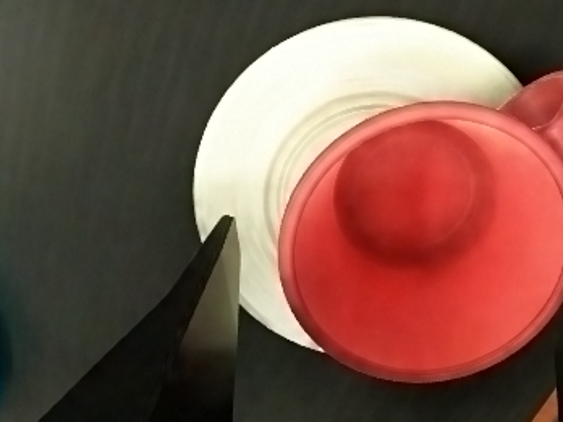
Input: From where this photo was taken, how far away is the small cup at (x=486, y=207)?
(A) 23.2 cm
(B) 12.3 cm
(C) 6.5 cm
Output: (B)
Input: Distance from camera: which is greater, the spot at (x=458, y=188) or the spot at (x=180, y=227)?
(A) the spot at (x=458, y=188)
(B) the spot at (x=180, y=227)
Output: (B)
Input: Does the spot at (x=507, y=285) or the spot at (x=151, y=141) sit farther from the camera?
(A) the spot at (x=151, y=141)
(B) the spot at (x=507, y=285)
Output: (A)
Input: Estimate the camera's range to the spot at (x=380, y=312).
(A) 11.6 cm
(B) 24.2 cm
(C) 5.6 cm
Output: (A)
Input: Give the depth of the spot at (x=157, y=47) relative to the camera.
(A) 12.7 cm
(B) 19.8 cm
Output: (A)
